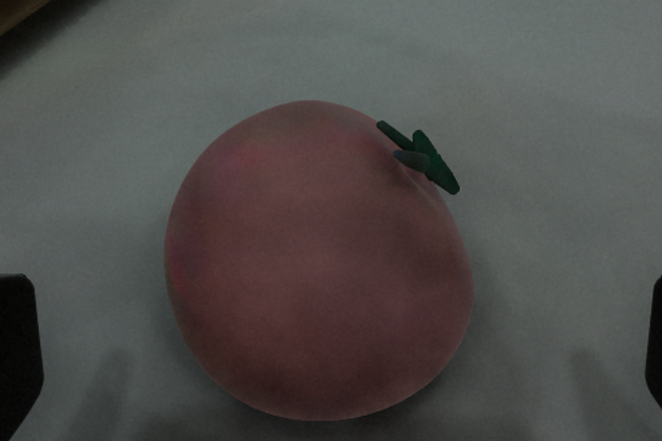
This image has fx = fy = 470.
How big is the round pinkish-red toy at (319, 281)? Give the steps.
Physical size ≈ 5.6 cm
Edges: (292, 101), (340, 419)
Apparent size = sqrt((340 - 292)^2 + (419 - 101)^2) = 322 px
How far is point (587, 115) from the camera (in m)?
0.160
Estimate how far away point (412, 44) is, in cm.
18.5
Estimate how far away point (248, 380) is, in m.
0.077
